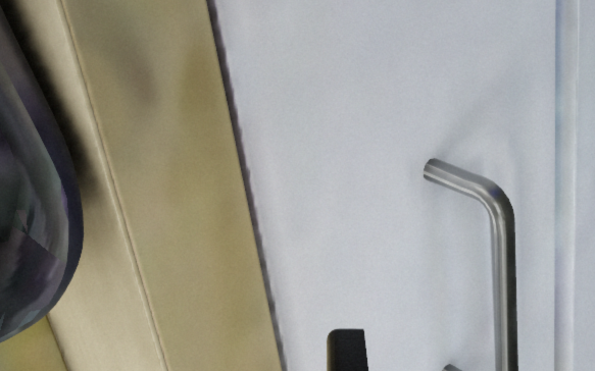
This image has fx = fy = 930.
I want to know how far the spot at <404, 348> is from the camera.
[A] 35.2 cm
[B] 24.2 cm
[A] 35.2 cm
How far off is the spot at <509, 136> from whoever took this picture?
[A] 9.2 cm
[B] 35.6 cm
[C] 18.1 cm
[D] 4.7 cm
[B] 35.6 cm
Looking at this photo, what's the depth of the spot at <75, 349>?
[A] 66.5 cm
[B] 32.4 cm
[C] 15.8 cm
[B] 32.4 cm
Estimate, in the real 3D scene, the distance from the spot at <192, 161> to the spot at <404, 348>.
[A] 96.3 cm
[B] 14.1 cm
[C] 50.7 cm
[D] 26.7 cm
[B] 14.1 cm
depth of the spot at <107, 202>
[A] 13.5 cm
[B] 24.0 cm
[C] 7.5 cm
[B] 24.0 cm
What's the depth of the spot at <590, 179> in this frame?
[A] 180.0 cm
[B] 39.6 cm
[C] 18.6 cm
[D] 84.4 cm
[B] 39.6 cm
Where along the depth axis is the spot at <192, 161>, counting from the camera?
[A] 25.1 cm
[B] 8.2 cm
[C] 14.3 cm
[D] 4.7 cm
[A] 25.1 cm
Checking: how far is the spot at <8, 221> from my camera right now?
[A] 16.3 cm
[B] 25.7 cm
[B] 25.7 cm
